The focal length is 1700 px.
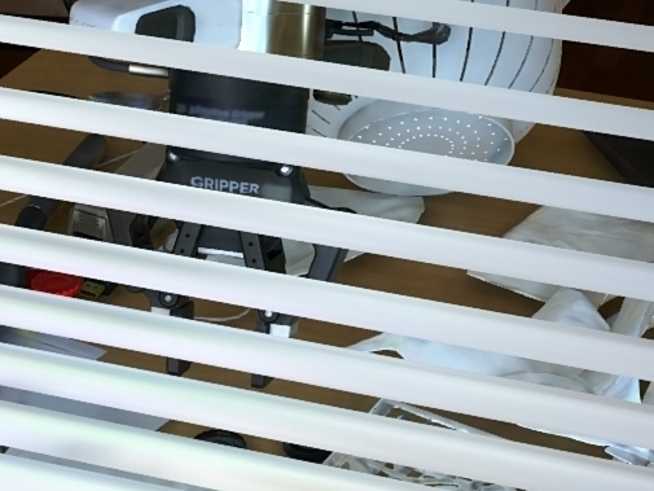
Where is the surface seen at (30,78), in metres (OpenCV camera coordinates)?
(-0.248, -0.140, 1.427)

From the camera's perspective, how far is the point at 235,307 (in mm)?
1104

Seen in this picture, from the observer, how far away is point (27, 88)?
140.8 centimetres

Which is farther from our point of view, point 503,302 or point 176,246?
point 503,302

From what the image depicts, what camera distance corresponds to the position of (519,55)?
1160 mm

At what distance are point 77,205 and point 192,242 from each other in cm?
25.3

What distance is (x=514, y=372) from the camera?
0.965 metres

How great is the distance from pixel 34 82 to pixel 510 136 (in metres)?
0.445

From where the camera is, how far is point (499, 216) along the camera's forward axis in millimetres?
1230

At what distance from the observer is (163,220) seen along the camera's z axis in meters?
1.195

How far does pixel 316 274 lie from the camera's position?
902 millimetres

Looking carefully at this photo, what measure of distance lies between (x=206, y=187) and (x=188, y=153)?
31 mm

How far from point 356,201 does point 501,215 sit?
10.6 centimetres

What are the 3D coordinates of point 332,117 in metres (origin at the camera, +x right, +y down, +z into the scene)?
(0.004, -0.089, 1.183)

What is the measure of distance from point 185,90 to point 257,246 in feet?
0.300

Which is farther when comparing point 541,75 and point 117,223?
point 541,75

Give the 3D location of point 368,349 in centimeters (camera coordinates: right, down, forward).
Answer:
(2.4, 5.9, 97.4)

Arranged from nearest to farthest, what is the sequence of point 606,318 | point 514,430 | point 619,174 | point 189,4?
point 189,4 < point 514,430 < point 606,318 < point 619,174

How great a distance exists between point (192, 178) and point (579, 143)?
51.6 cm

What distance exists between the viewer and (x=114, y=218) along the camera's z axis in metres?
0.926

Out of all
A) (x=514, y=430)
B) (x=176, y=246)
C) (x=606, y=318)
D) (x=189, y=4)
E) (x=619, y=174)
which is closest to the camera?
(x=189, y=4)

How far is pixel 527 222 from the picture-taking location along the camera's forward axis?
47.08 inches

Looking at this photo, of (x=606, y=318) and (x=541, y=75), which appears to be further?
(x=541, y=75)
